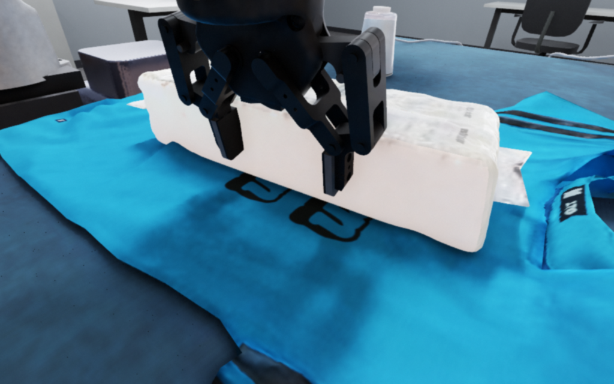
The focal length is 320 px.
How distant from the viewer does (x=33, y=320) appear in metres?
0.17

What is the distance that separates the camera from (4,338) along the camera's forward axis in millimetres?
158

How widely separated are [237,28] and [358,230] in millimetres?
147

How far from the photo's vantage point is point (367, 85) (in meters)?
0.15

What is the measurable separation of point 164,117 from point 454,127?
249mm

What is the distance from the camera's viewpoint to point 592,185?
0.966ft

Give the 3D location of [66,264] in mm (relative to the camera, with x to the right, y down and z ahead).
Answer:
(-148, 45, 198)

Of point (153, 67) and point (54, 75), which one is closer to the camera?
point (54, 75)

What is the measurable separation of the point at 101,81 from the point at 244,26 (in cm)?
56.5

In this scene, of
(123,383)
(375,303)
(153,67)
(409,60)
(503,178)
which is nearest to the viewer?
(123,383)

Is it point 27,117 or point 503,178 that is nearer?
point 503,178

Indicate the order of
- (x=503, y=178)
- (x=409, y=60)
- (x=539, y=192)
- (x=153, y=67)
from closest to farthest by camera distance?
(x=503, y=178) < (x=539, y=192) < (x=153, y=67) < (x=409, y=60)

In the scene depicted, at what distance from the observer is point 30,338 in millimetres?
158

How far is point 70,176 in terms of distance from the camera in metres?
0.27

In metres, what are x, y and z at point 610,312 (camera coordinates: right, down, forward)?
(0.141, 0.056, 0.149)

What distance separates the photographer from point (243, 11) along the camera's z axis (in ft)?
0.45

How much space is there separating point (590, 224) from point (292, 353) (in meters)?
0.20

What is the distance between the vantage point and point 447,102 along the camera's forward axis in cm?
25.1

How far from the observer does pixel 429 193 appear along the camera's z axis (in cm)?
19.9

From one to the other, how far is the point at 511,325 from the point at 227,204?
0.19 meters

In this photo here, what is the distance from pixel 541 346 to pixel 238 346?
141 mm

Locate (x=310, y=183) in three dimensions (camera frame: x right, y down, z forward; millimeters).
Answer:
(3, -6, 249)

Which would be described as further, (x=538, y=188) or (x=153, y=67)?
(x=153, y=67)
